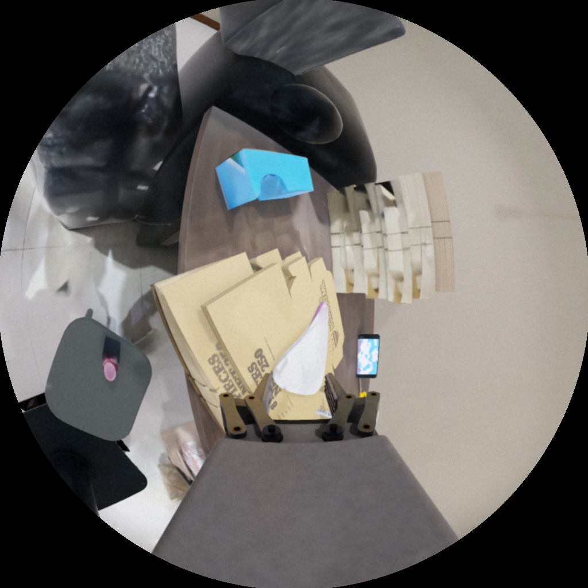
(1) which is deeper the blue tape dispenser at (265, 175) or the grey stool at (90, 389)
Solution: the grey stool
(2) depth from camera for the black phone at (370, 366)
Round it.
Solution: about 0.64 metres
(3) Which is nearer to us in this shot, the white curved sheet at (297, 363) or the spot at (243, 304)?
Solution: the spot at (243, 304)
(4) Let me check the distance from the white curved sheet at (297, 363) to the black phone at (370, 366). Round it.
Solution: about 0.50 metres
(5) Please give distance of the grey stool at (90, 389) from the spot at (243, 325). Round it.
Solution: about 0.49 metres
